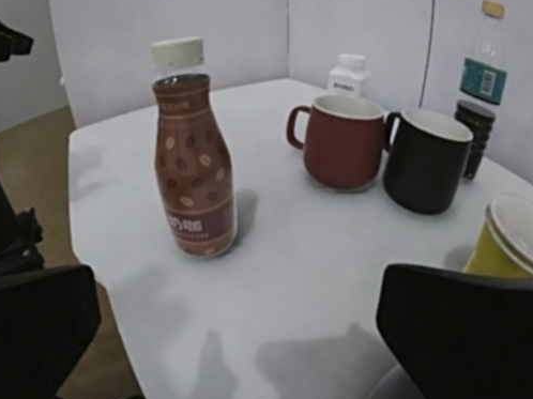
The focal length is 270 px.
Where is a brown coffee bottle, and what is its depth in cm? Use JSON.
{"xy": [181, 144], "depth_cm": 16.2}
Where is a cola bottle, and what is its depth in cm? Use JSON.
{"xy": [476, 72], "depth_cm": 21.5}
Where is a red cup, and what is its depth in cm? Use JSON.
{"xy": [341, 155], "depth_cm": 25.3}
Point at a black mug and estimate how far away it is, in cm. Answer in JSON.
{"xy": [443, 154], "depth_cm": 20.5}
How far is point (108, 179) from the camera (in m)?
0.33
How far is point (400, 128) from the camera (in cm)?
24.1
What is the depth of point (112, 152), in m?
0.40
